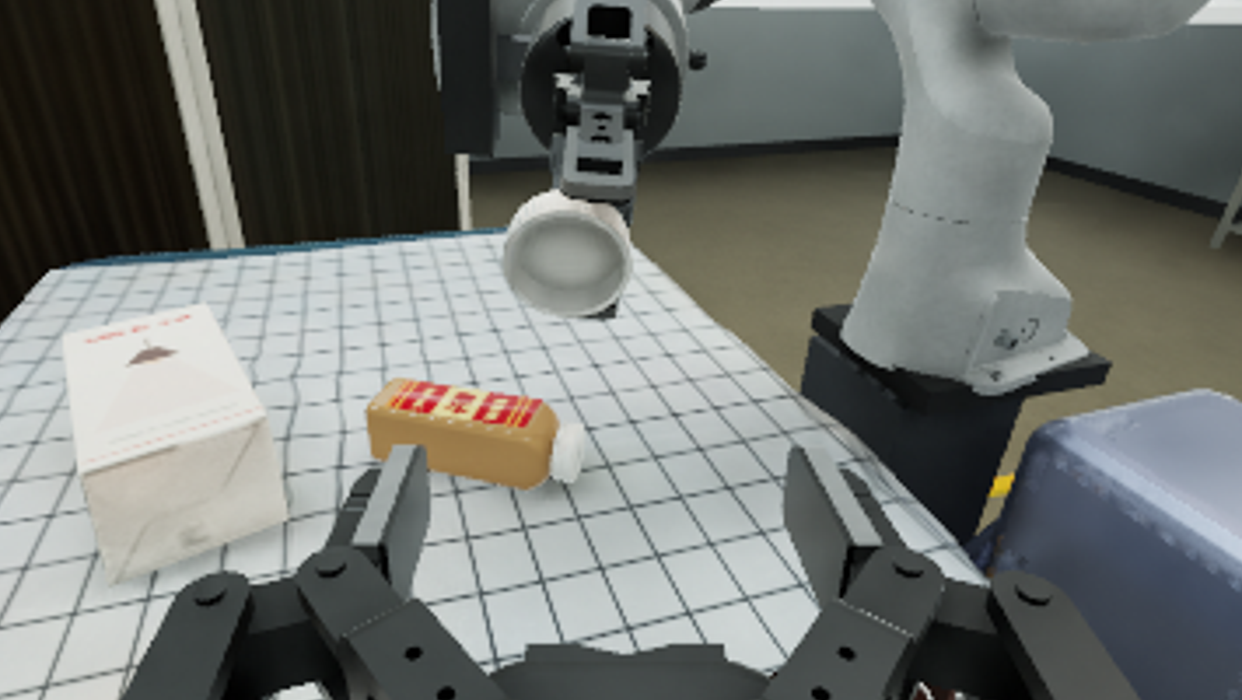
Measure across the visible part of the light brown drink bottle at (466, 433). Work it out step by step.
Real size ≈ 14.0 cm
Opposite edges: (364, 418), (552, 447)
Size in the image = √((552 − 364)² + (447 − 418)²) = 190 px
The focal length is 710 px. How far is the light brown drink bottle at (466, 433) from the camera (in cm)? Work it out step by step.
Depth = focal length × real size / size in the image = 710 × 14.0 / 190 = 52.3 cm
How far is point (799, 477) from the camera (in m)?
0.159
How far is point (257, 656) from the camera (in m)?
0.119
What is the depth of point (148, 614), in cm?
40.7
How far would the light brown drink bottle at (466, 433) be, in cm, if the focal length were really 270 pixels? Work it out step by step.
Depth = focal length × real size / size in the image = 270 × 14.0 / 190 = 19.9 cm
